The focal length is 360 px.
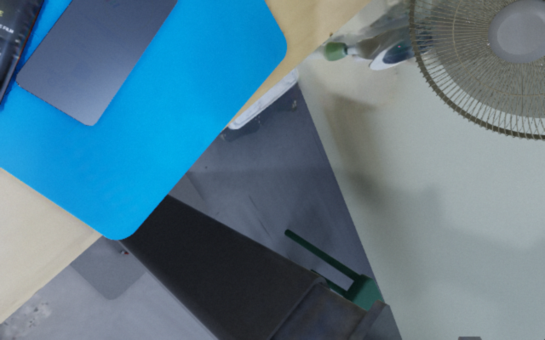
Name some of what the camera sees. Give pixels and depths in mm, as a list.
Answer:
- standing fan (493, 32): 534 mm
- dark grey rectangular sheet (79, 50): 294 mm
- blue mat (147, 154): 351 mm

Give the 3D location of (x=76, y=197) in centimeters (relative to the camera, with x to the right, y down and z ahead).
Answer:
(-17.4, 2.4, 31.7)

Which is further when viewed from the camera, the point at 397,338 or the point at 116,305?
the point at 116,305

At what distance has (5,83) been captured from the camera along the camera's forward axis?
26.5 cm

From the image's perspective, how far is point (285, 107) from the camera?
147.4 cm

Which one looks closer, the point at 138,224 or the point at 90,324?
the point at 138,224

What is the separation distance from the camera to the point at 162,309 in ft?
4.168

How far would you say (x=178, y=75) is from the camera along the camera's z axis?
1.171 feet

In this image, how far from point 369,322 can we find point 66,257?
336 millimetres

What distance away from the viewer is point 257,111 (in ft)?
4.332

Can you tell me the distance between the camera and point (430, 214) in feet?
4.813

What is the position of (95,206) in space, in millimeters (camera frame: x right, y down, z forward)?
(-162, 33, 329)

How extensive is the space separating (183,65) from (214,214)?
3.370ft

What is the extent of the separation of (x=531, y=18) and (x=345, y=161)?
115.4cm

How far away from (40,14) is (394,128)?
3.904 feet

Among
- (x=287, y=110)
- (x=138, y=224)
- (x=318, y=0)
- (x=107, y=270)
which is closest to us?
(x=138, y=224)

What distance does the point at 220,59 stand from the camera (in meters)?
0.385

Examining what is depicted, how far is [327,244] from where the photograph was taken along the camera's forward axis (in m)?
1.831
